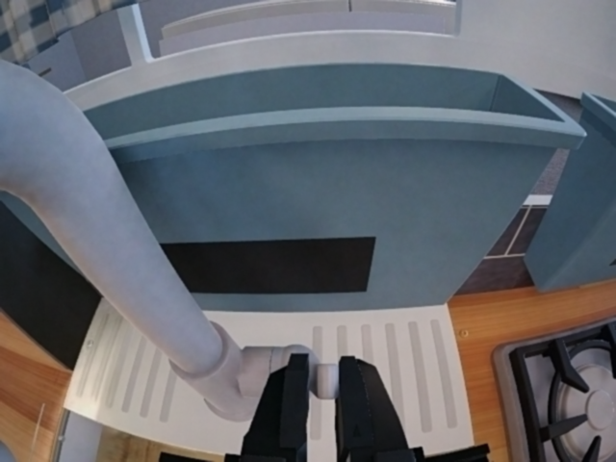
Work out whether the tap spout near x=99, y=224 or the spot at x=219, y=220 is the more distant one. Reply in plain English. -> That's the spot at x=219, y=220.
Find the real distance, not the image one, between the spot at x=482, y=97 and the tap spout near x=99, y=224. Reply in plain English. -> I get 5.8 inches.
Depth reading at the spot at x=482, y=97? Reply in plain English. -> 4.3 inches or so.
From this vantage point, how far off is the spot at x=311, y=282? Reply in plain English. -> Around 5.7 inches.
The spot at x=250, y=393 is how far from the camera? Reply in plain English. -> Looks like 5.7 inches.
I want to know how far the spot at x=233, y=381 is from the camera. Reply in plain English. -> 5.6 inches, roughly.
